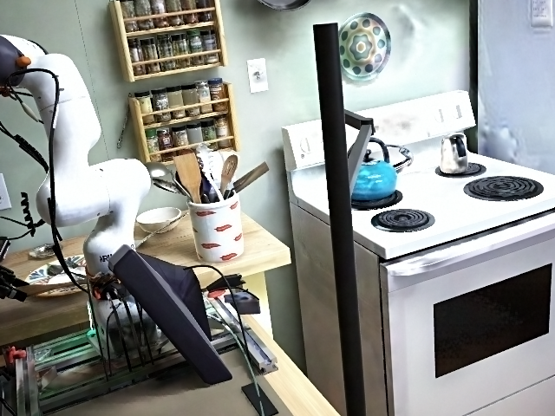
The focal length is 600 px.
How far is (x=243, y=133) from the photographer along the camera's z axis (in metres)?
2.14

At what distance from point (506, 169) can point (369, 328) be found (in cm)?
80.8

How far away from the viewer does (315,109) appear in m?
2.23

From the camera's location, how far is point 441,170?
7.096 ft

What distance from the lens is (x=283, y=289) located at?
2.39m

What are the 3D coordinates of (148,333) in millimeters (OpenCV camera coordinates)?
(-279, 272, 1297)

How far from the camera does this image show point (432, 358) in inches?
71.39

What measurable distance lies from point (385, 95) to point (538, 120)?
0.56 m

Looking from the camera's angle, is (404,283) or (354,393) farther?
(404,283)

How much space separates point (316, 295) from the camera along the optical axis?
2168mm

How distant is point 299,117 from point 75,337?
1162 millimetres

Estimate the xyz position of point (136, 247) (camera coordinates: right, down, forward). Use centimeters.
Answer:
(-43.1, 12.1, 183.0)

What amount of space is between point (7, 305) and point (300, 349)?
50.56 inches

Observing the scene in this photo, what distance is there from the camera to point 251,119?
2.14 metres

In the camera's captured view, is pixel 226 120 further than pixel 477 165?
No

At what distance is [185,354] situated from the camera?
3.892 ft
